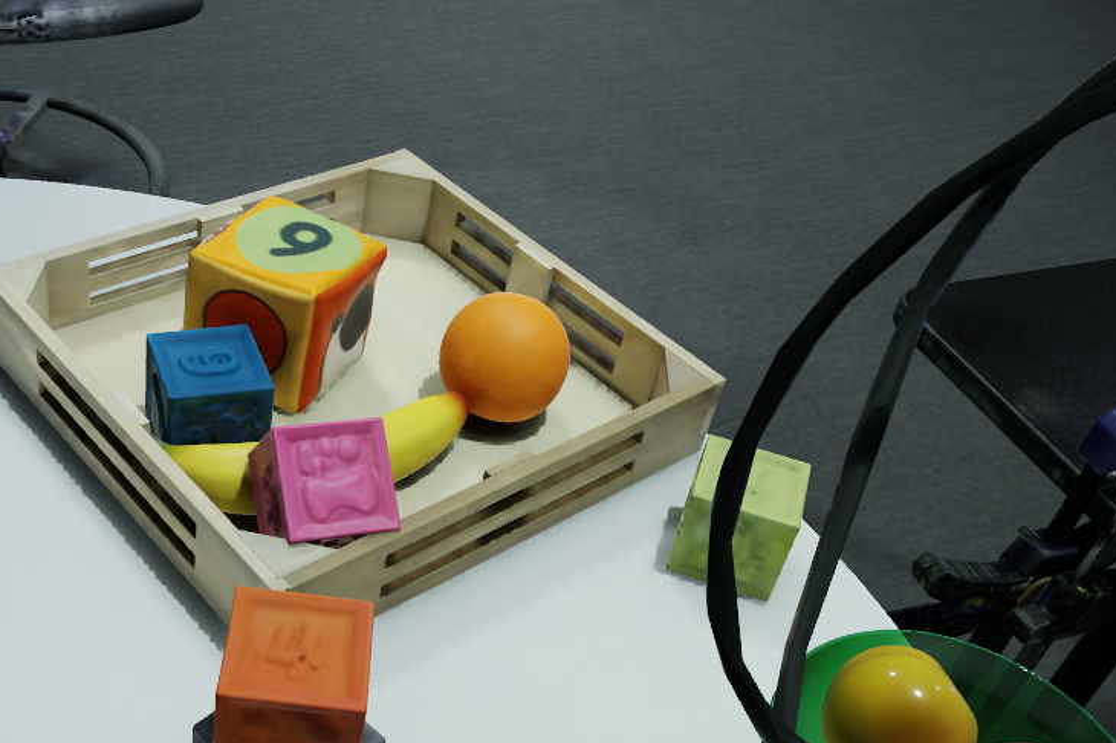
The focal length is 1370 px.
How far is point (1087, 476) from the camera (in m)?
0.70
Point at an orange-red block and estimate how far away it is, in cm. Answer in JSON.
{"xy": [292, 691], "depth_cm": 48.1}
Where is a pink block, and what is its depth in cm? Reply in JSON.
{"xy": [301, 483], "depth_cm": 61.6}
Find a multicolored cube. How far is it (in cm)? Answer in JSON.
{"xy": [315, 304], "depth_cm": 70.3}
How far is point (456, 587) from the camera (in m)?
0.68
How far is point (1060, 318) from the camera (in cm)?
83.5
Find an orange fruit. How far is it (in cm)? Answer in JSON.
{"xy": [508, 360], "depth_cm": 72.2}
